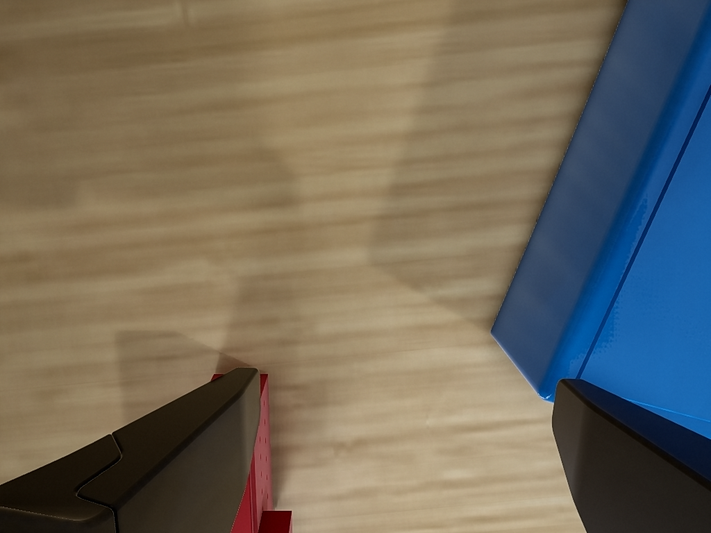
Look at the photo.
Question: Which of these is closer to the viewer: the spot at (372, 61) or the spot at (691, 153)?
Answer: spot at (691, 153)

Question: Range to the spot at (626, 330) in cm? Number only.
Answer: 12.3

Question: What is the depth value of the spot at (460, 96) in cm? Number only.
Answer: 15.4

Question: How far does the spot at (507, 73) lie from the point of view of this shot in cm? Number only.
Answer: 15.3

